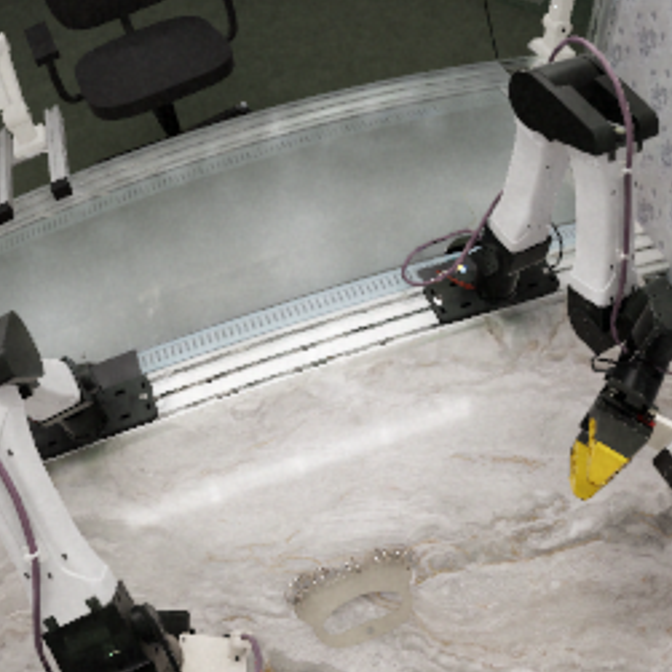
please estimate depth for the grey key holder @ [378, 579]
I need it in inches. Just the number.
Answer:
27.9
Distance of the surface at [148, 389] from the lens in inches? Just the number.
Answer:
33.8
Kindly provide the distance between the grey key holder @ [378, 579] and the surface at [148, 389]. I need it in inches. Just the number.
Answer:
15.8
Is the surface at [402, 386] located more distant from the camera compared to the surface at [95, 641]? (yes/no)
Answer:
Yes
